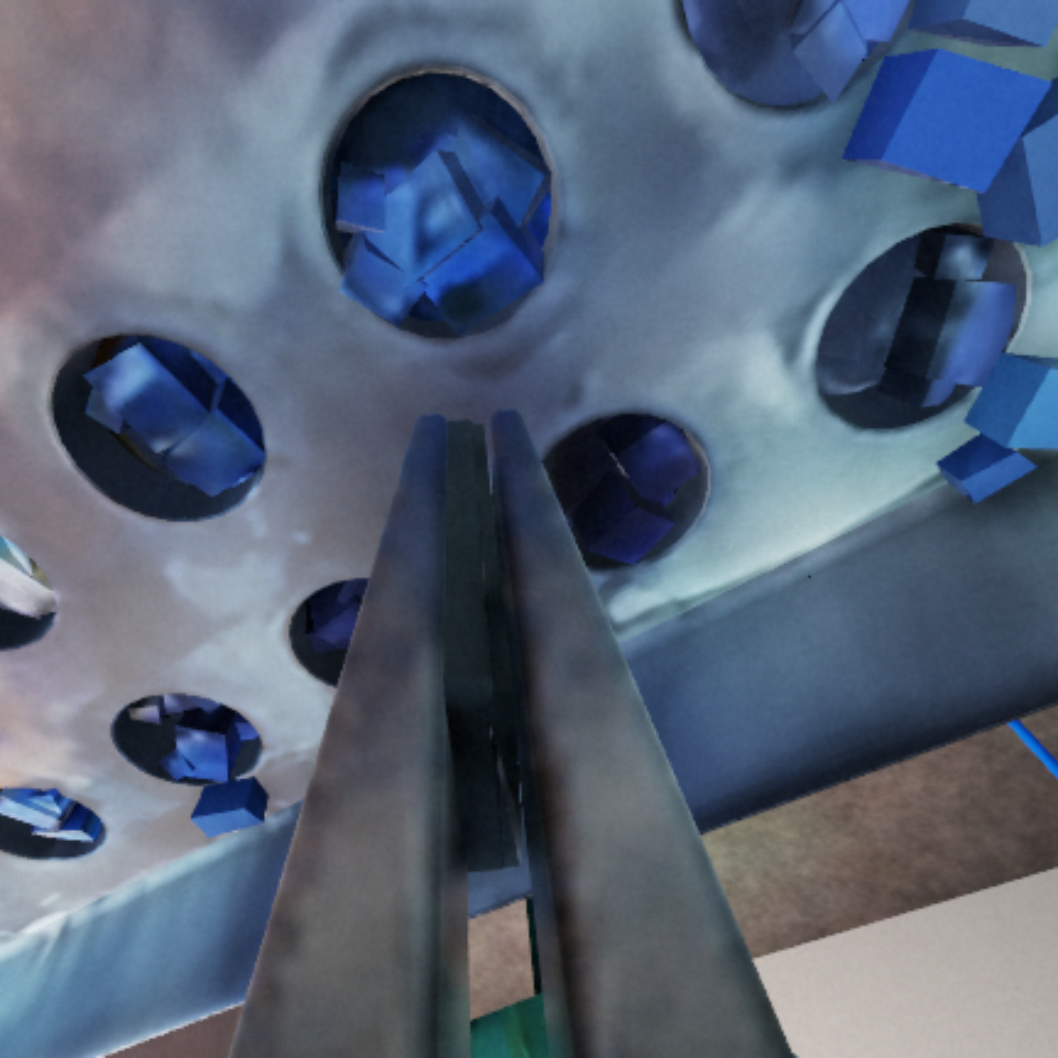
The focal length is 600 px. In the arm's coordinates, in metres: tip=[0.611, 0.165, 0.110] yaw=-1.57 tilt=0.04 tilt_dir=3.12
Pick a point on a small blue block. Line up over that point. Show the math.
Small blue block: pixel (922, 131)
Spot straight below the gripper: (468, 407)
Gap right in the picture: about 0.058 m
Gap up in the picture: about 0.037 m
Picture right, in the arm's axes = (cos(yaw), sin(yaw)) = (cos(-1.57), sin(-1.57)) = (0.001, -1.000)
Picture up, in the arm's axes = (-sin(yaw), cos(yaw)) = (1.000, 0.001)
Move = gap right * picture right + gap up * picture up = 0.058 * (0.001, -1.000) + 0.037 * (1.000, 0.001) = (0.037, -0.058) m
Target = tip + move = (0.611, 0.165) + (0.037, -0.058) = (0.648, 0.107) m
Length of the move = sqrt(0.037^2 + (-0.058)^2) = 0.069 m
Already lined up (within 0.02 m)? 0.069 >= 0.02, so no
